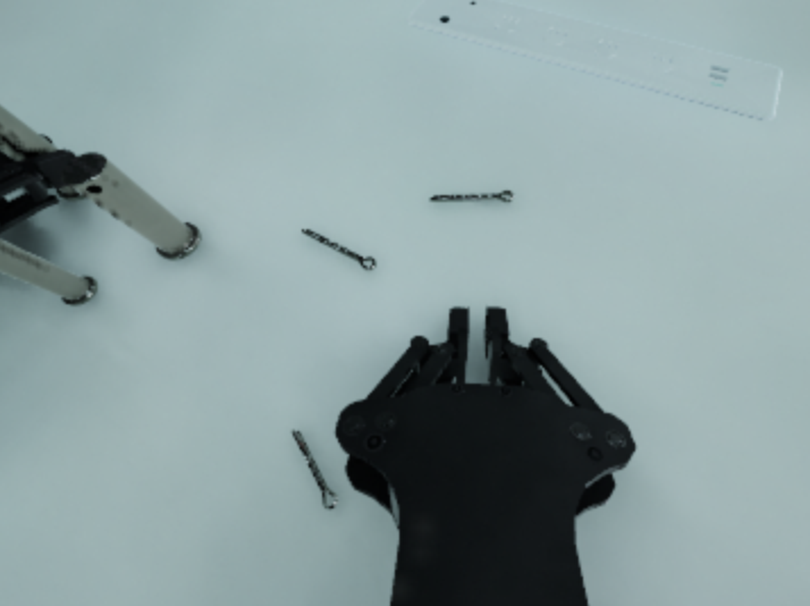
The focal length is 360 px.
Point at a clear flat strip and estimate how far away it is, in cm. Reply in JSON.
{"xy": [688, 64], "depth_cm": 27.5}
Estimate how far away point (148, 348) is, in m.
0.195
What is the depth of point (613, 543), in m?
0.151
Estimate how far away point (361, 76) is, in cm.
28.7
